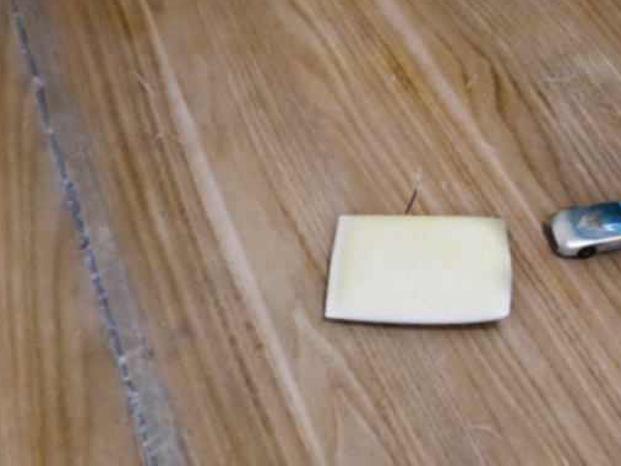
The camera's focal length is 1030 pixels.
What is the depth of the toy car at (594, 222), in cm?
60.5
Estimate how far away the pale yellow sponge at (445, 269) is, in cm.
59.8
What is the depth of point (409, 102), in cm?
70.4
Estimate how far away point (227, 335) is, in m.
0.607
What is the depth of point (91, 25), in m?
0.806
